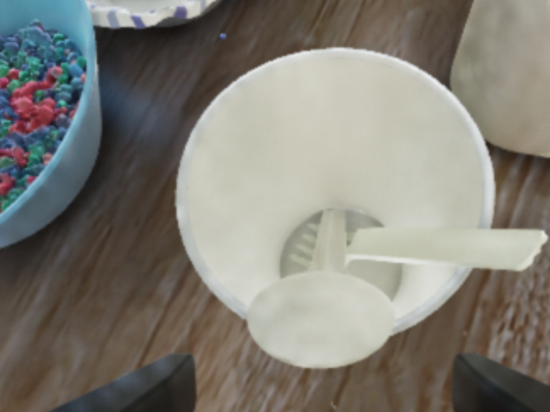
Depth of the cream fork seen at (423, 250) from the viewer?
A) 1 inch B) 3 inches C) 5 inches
C)
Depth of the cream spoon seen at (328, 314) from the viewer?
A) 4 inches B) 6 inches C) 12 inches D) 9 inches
A)
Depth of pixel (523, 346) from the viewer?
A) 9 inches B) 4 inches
A)
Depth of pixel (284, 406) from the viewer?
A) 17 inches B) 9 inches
B)
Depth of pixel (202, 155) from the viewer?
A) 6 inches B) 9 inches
A)
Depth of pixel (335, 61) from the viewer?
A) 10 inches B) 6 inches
B)
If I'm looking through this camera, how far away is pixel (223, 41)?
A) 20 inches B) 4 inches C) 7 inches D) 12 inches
D)
